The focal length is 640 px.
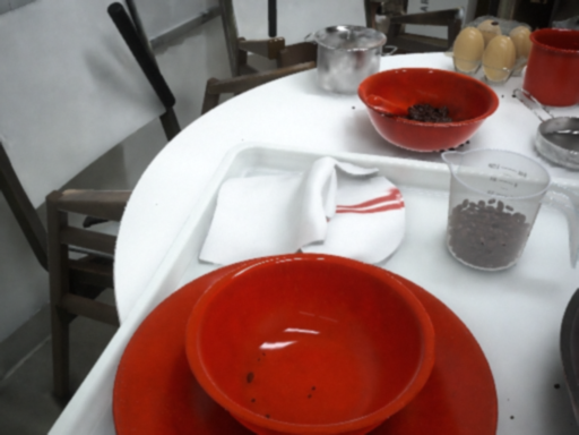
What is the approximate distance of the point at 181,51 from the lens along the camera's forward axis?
166.6 cm

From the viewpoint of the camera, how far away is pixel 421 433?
1.373ft

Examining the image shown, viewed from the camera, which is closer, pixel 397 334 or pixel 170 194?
pixel 397 334

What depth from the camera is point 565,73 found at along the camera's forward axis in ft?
2.701

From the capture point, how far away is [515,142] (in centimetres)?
77.3

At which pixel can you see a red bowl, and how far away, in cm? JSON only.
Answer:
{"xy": [430, 88], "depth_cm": 81.7}

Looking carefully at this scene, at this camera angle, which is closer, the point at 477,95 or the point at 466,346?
the point at 466,346

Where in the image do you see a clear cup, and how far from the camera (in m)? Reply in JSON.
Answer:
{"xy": [484, 185], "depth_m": 0.593}

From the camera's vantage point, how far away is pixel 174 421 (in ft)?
1.371

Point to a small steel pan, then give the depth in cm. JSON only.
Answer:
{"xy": [559, 143], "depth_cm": 76.9}

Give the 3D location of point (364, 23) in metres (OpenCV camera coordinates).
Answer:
(0.217, -0.560, 1.839)

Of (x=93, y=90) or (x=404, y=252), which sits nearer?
(x=404, y=252)

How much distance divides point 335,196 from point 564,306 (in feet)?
0.715

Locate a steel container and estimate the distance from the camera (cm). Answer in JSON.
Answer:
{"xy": [331, 66], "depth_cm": 86.4}

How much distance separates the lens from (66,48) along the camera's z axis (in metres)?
1.176

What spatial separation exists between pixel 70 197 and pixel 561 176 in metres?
0.682

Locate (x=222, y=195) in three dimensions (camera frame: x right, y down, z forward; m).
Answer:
(-0.066, -0.022, 0.628)

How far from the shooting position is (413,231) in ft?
2.016

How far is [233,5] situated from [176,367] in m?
1.369

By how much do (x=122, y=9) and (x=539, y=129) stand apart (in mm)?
749

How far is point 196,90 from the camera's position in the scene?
5.830 ft

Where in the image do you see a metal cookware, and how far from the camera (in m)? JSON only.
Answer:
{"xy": [342, 36], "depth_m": 0.877}
